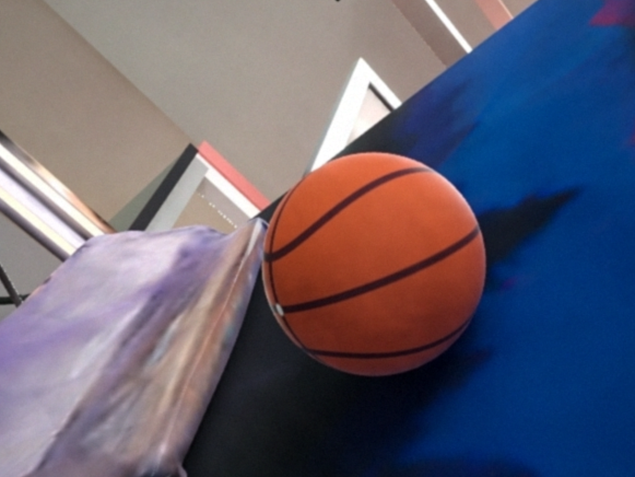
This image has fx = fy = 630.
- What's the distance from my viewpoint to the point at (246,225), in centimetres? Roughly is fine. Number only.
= 36
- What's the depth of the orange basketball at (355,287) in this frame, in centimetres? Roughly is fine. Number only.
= 15
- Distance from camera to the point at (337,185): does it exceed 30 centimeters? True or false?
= false
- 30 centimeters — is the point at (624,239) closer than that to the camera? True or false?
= true
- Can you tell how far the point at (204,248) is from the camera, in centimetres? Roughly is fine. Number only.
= 36
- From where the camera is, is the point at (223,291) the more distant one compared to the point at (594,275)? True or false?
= true
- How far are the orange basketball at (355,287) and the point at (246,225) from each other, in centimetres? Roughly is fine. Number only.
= 22
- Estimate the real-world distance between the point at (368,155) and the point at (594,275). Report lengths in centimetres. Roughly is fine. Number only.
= 6
